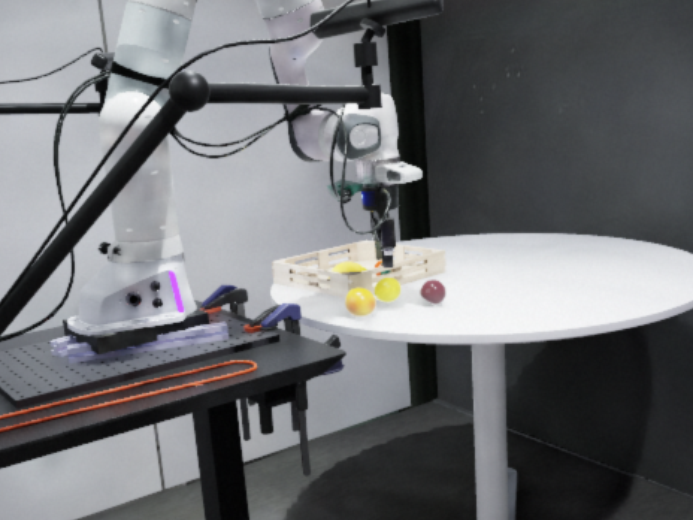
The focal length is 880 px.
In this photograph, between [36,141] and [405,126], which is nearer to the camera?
[36,141]

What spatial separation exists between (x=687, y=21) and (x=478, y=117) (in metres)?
0.806

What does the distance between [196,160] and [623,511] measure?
1583mm

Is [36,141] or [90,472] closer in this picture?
[36,141]

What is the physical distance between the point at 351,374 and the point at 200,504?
0.723m

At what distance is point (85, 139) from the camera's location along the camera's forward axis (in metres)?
2.446

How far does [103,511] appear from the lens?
260.9cm

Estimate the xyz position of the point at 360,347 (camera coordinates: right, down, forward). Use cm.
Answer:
(5.0, 30.7, 309.0)

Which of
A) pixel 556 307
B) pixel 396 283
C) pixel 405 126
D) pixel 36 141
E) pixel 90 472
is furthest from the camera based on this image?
pixel 405 126

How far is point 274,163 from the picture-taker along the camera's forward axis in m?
2.799

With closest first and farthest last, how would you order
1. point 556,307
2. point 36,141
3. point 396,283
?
1. point 556,307
2. point 396,283
3. point 36,141

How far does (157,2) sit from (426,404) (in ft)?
7.120

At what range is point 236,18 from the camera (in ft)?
8.742

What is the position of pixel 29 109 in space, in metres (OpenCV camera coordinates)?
(-0.683, -0.323, 1.921)

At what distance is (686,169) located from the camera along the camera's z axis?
2.283 meters

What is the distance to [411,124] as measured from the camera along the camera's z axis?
10.186ft

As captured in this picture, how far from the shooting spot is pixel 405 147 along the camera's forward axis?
310.2 centimetres

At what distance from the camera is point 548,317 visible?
164.3 centimetres

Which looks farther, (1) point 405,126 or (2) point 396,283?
(1) point 405,126

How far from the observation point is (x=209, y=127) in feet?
8.715

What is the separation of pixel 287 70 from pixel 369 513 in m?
1.364

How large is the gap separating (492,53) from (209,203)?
1001 millimetres

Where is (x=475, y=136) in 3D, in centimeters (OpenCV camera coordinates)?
(42.6, -40.6, 291.0)
